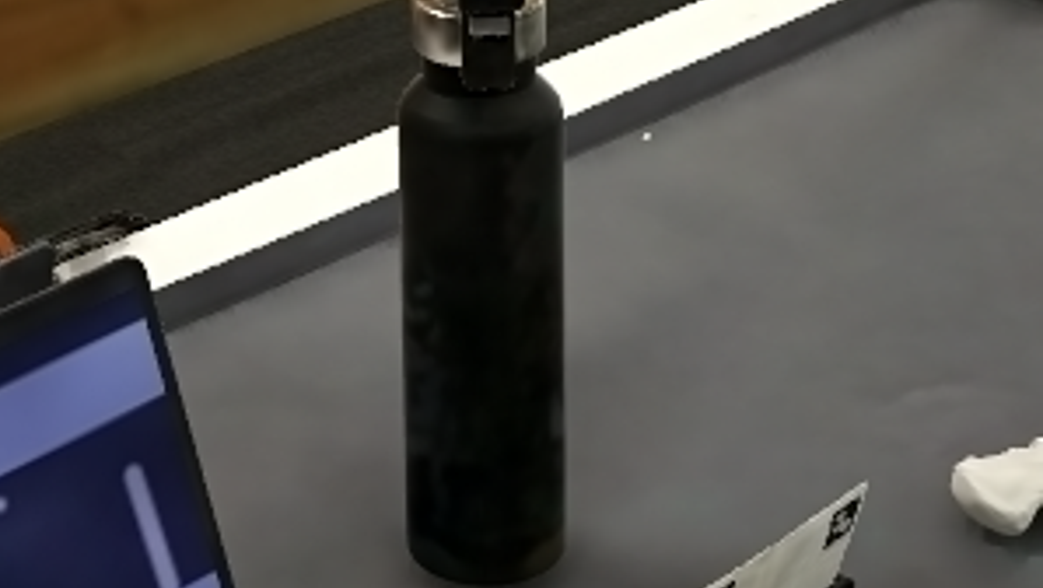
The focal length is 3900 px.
- Let me know whether the black flask seen at 512,498 exceeds 0.03 meters in width.
A: No B: Yes
- B
